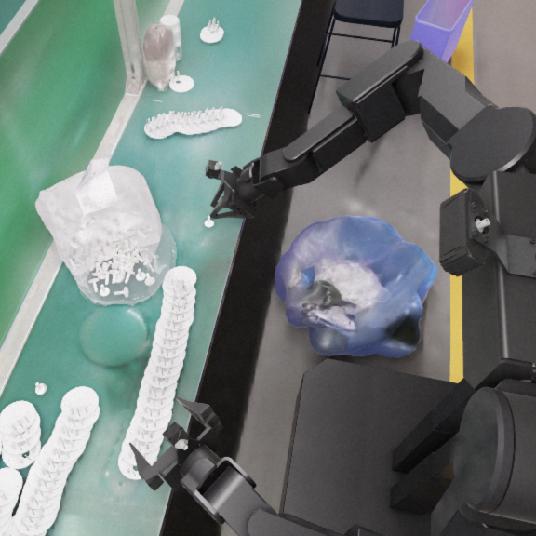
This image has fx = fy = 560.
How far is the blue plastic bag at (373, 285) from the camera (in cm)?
189.9
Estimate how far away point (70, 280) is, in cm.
116.0
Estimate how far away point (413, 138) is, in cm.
245.2
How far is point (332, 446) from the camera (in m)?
1.482
